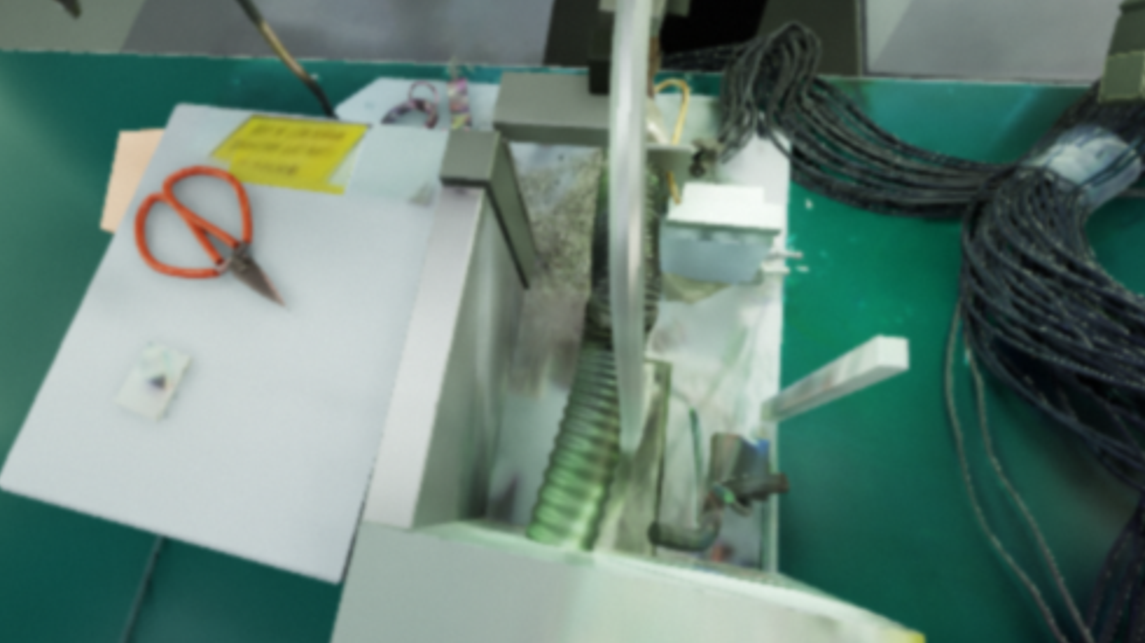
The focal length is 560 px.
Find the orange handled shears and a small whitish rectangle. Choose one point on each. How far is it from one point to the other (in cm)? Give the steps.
Orange handled shears: at (248, 277), depth ~ 29.3 cm
Small whitish rectangle: at (157, 393), depth ~ 28.2 cm
Offset in the image plane ~ 7.1 cm
Depth offset = 29.3 - 28.2 = 1.1 cm
Distance = sqrt(offset in the image plane**2 + depth offset**2) = sqrt(7.1**2 + 1.1**2) = 7.2 cm
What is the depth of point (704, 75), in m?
0.50
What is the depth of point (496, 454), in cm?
40.0
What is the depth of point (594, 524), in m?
0.28
